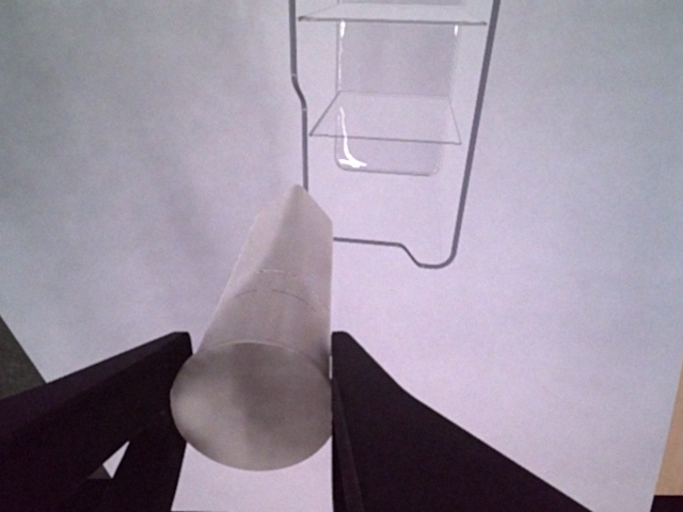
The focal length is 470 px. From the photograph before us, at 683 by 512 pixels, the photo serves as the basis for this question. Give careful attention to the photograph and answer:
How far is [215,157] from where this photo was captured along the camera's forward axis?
27.9cm

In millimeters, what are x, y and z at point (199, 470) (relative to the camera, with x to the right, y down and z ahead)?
(-137, 207, 447)

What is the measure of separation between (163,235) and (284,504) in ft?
0.988

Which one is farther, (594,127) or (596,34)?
(594,127)

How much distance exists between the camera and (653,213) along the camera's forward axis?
0.854ft

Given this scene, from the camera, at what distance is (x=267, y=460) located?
79 millimetres

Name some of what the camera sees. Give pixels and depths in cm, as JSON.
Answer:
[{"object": "white glue stick", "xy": [289, 222], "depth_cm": 11.7}]

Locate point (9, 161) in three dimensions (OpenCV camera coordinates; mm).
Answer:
(-216, -61, 299)

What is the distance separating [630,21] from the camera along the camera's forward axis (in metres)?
0.217

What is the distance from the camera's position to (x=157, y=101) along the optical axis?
26.6 centimetres

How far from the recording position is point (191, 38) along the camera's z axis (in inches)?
9.68

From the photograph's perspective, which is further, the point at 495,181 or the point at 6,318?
the point at 6,318

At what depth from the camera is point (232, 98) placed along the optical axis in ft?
0.851

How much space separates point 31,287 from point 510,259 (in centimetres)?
34.7

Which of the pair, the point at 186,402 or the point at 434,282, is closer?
the point at 186,402

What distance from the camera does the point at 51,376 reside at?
403mm

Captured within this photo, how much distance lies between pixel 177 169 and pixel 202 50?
0.238 ft

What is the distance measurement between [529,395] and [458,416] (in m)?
0.056
